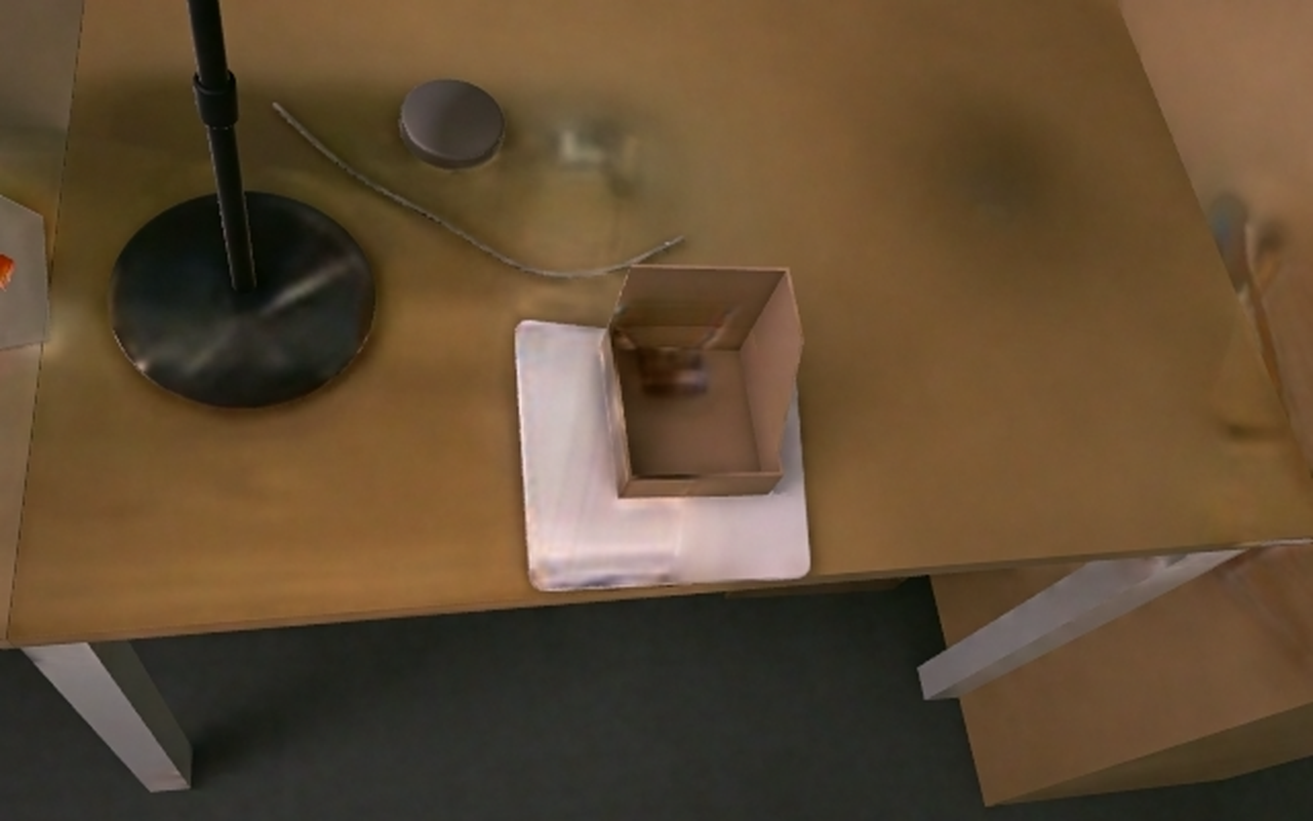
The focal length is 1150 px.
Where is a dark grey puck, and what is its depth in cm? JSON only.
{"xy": [450, 142], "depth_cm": 104.1}
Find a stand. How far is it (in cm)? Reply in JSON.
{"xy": [277, 298], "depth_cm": 92.9}
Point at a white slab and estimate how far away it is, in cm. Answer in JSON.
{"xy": [749, 540], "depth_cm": 94.3}
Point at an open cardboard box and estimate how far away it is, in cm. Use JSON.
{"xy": [719, 411], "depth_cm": 99.0}
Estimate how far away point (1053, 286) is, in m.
1.162
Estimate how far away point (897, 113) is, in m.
1.224
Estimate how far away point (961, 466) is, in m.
1.035
